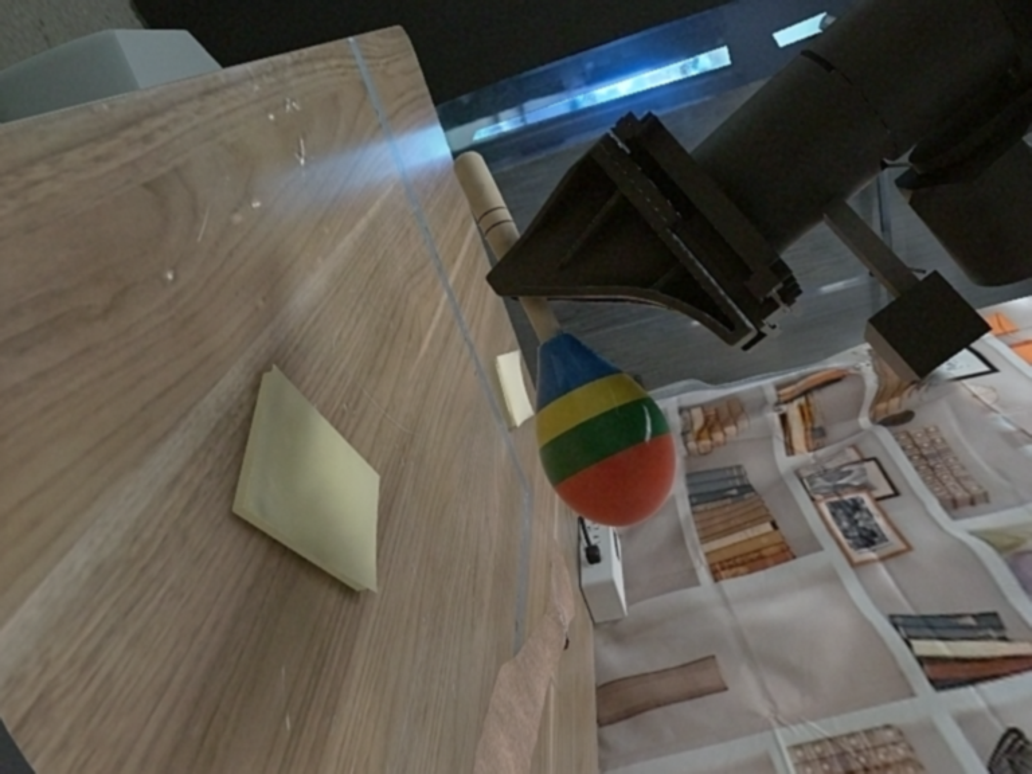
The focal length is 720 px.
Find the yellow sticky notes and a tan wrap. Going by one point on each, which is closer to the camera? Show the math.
Yellow sticky notes: at (507, 390), depth ≈ 76.2 cm
Tan wrap: at (516, 702), depth ≈ 55.6 cm
Comparison: 55.6 < 76.2
Closer: tan wrap
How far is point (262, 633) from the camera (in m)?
0.279
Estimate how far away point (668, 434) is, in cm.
30.6
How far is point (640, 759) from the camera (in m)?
0.768
